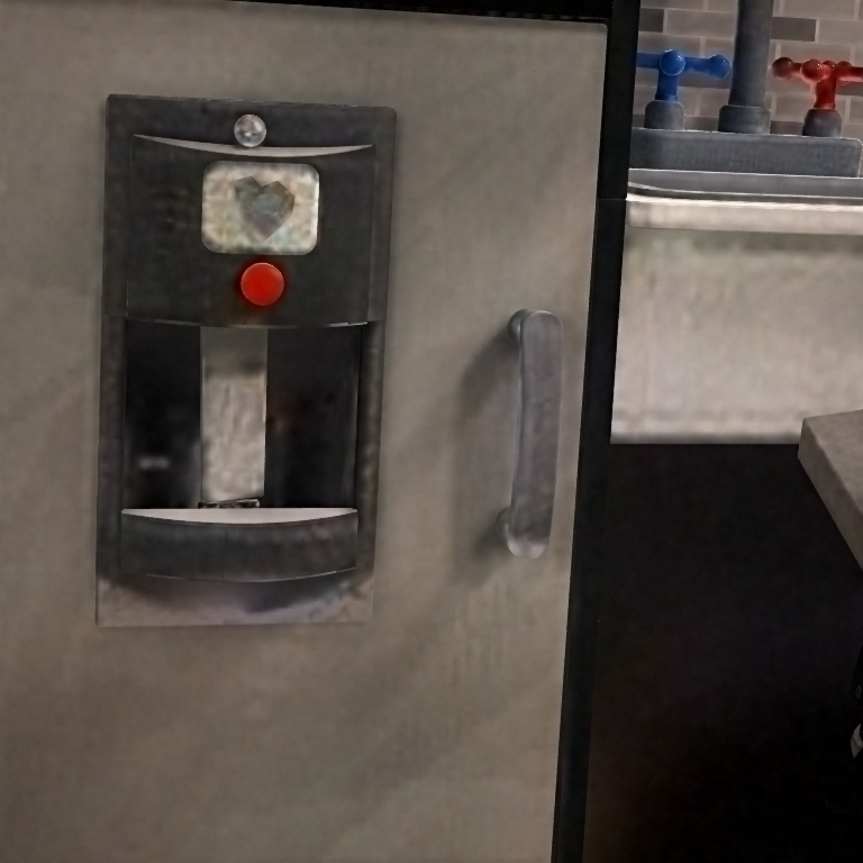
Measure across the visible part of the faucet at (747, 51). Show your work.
Real span ~ 1.8 cm
Opposite edges: (732, 50), (768, 54)
Span in pixels = sqrt((768 - 732)**2 + (54 - 50)**2) = 36 px
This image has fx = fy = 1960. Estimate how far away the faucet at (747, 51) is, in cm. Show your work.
Distance from the camera = focal length * real span / span in pixels = 1960 * 1.8 / 36 = 98.0 cm
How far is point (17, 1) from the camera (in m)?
0.706
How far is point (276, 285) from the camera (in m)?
0.715
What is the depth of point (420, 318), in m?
0.766
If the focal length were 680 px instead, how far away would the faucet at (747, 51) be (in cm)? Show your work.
Distance from the camera = focal length * real span / span in pixels = 680 * 1.8 / 36 = 34.0 cm
